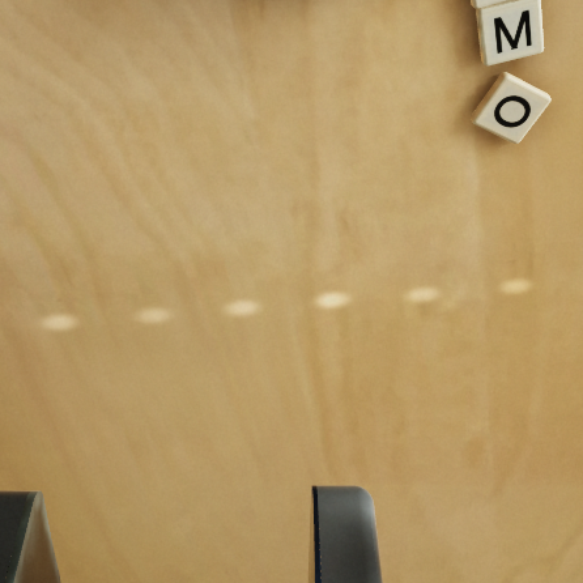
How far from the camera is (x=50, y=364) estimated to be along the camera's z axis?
34.2 cm

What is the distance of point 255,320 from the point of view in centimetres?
33.6

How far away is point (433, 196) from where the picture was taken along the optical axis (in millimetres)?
309

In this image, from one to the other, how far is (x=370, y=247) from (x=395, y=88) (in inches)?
2.41

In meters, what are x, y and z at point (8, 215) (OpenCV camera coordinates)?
(-0.096, -0.026, 0.301)

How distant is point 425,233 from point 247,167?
68mm

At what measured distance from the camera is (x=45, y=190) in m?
0.296

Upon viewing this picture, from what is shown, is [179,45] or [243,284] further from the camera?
[243,284]

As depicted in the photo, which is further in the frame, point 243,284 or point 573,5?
point 243,284

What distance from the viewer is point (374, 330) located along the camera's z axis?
34.3 cm

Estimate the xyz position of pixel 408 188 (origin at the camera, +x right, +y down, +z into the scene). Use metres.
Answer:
(0.040, -0.035, 0.306)

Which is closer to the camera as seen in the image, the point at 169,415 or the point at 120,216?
the point at 120,216

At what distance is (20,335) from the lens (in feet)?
1.090

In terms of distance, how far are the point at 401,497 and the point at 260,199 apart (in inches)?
6.57

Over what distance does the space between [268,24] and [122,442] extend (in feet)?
0.612

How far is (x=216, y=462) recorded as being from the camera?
1.248 ft

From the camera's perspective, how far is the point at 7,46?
0.870ft

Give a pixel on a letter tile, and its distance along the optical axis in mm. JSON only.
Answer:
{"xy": [519, 101], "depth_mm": 284}
